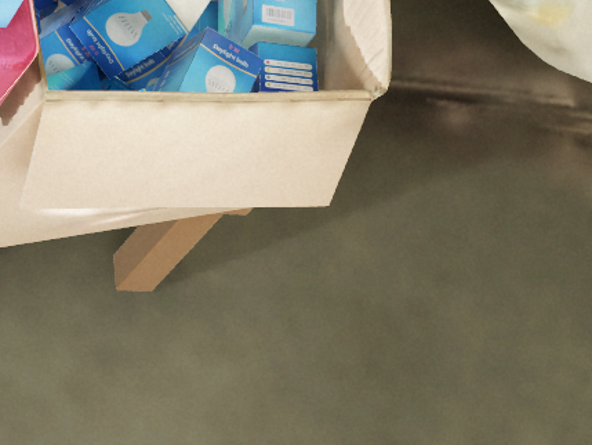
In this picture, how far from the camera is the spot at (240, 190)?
2.49 m
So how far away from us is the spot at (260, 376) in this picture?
3.12 m
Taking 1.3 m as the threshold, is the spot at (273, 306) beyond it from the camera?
yes
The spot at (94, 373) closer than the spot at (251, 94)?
no
